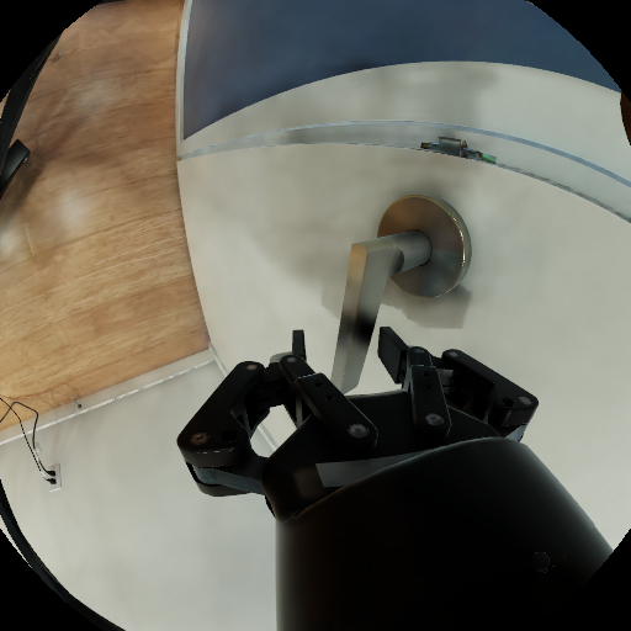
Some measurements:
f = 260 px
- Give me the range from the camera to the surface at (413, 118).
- 12.8 cm.
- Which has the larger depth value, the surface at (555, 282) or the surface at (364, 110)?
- The surface at (364, 110).
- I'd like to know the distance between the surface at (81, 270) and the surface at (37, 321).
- 29.8 cm.
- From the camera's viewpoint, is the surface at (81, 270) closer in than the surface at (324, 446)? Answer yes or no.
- No.
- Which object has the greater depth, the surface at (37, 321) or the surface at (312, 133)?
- The surface at (37, 321).
